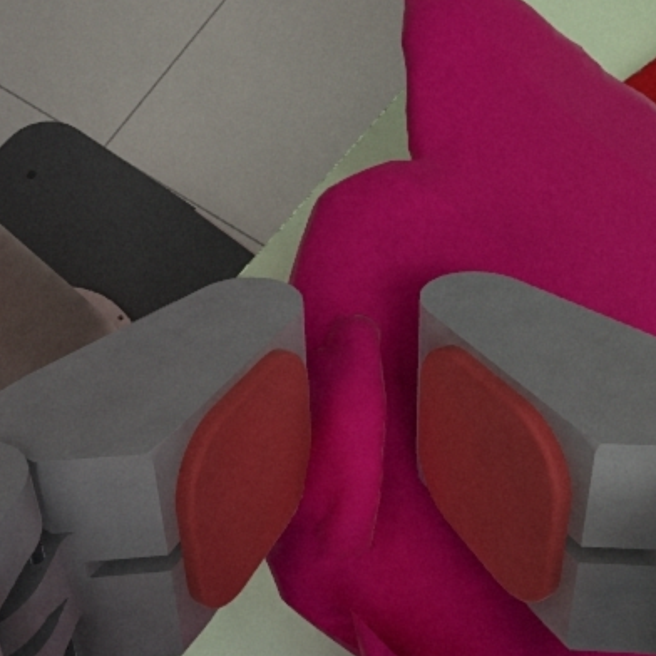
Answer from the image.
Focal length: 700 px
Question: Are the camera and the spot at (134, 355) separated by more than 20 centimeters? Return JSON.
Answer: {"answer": false}

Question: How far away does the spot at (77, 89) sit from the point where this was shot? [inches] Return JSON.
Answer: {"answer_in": 44.6}

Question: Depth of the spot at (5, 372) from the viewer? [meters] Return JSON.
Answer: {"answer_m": 0.495}

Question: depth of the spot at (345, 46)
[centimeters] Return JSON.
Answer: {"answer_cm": 118.0}

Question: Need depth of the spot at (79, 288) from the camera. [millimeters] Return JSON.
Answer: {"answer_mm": 814}

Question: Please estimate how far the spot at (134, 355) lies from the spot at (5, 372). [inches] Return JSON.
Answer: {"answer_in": 17.4}

